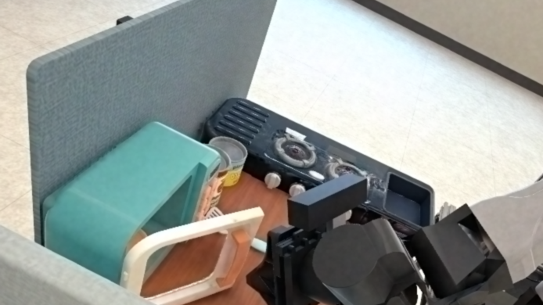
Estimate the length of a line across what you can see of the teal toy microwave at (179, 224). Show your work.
Physical span: about 20.2 cm
Opposite edges: (79, 172), (245, 258)
Span in pixels = sqrt((245 - 79)^2 + (258 - 172)^2) = 187 px
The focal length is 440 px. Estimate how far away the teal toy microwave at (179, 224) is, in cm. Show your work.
Depth = focal length * physical span / span in pixels = 440 * 20.2 / 187 = 47.5 cm
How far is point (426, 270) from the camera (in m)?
0.399
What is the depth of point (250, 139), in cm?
80.9
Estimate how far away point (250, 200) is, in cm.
75.8
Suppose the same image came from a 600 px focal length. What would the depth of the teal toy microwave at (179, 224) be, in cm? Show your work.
Depth = focal length * physical span / span in pixels = 600 * 20.2 / 187 = 64.8 cm
